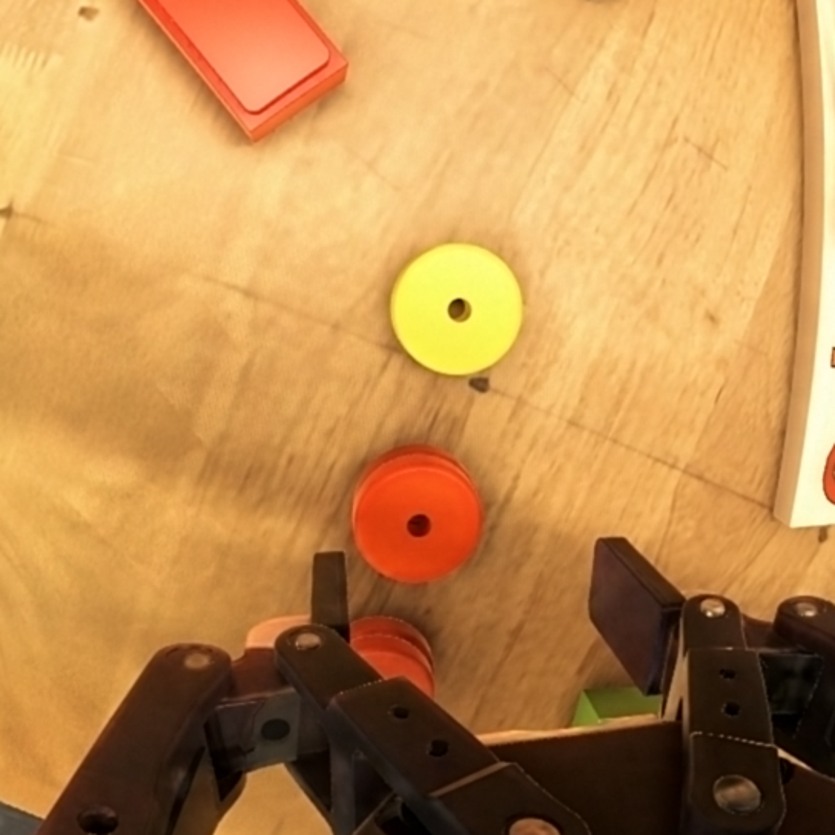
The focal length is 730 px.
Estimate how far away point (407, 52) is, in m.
0.189
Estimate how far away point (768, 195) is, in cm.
20.1
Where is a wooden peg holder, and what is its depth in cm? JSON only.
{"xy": [834, 465], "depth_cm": 21.2}
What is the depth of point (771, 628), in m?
0.119
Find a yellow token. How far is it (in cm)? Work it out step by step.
Pixel: (433, 290)
Edge pixels: (391, 309), (521, 309)
Size in the image = 521 - 391 = 130 px
True size ≈ 3.7 cm
Depth = focal length × true size / size in the image = 730 × 3.7 / 130 = 20.8 cm
